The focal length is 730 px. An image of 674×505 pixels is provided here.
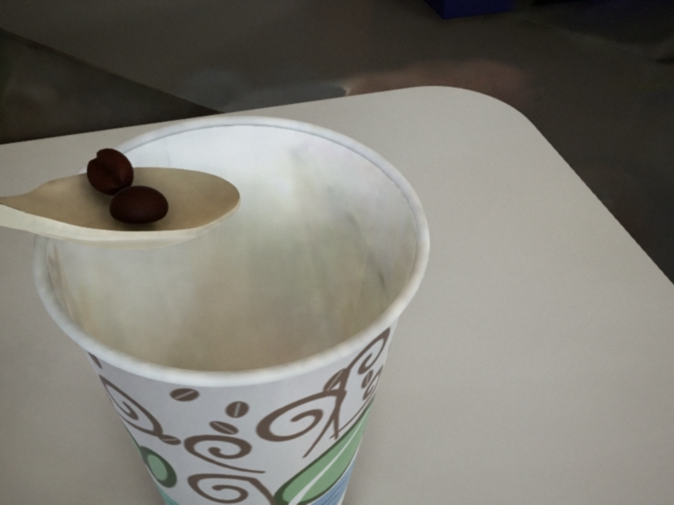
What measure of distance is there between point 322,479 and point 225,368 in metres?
0.072

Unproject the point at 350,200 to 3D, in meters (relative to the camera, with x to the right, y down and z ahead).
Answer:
(0.004, -0.014, 0.201)

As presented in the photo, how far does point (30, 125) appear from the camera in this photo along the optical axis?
56.7 cm

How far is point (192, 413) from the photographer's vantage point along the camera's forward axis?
15.2 centimetres

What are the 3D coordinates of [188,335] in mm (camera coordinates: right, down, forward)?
(-48, 27, 235)

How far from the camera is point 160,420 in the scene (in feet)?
0.520

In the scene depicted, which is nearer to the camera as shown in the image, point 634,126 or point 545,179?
point 545,179

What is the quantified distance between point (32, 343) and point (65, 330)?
0.512 ft

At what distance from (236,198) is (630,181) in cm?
159.8

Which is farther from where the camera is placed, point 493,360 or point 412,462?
point 493,360

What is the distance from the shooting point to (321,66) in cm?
188.2

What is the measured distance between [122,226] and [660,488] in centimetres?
20.5

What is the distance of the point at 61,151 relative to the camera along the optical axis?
37.3 cm

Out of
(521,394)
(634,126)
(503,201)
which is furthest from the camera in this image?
(634,126)

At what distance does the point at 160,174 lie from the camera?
6.24 inches

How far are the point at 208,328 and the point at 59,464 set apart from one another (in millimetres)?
70

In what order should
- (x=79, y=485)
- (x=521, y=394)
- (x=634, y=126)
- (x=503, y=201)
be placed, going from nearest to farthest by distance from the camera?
(x=79, y=485), (x=521, y=394), (x=503, y=201), (x=634, y=126)

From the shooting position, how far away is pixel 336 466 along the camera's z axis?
195mm

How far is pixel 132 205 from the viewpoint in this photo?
139 millimetres

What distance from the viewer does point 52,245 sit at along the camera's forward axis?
0.542ft

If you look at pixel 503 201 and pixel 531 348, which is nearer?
pixel 531 348

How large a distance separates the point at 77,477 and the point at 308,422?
0.397 ft

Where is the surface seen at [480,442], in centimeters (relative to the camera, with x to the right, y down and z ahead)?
(5.1, 6.8, 25.9)
